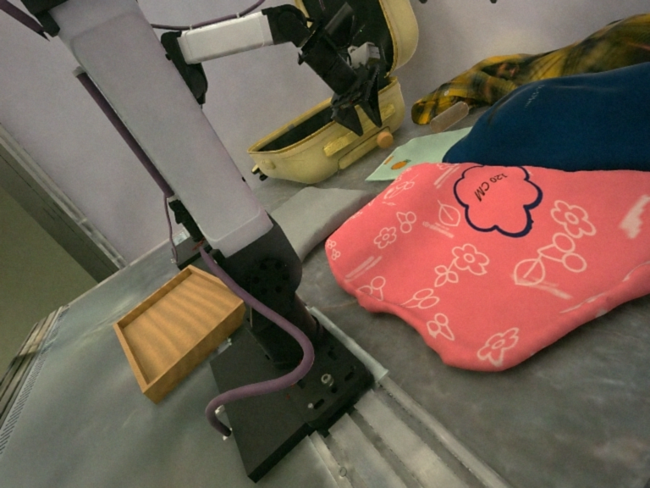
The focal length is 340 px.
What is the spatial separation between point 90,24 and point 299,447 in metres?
0.346

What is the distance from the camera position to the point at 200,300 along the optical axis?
0.605 meters

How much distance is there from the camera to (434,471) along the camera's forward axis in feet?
0.771

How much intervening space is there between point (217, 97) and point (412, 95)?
25.59 inches

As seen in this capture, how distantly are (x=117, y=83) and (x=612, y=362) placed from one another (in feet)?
1.303

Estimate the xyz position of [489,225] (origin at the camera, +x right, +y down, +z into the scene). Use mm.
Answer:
(190, -21, 393)

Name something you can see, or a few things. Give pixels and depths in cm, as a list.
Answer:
- translucent brownish cylinder (454, 117): 76.2 cm
- wooden tray wall (123, 320): 65.9 cm
- pinkish red cloth (489, 275): 34.3 cm

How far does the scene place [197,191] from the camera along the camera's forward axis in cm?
27.4

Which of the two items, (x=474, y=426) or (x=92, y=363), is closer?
(x=474, y=426)

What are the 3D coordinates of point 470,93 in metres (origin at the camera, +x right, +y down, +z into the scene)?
(0.331, -0.340, 0.773)

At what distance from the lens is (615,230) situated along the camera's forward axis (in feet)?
0.970

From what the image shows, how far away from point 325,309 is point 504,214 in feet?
0.789

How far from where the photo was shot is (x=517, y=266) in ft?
1.100

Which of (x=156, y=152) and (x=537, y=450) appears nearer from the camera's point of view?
(x=537, y=450)

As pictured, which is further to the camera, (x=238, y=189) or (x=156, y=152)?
(x=238, y=189)

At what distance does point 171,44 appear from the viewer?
2.098 ft

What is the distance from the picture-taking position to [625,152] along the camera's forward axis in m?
0.344

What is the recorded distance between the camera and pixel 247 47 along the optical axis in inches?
25.69
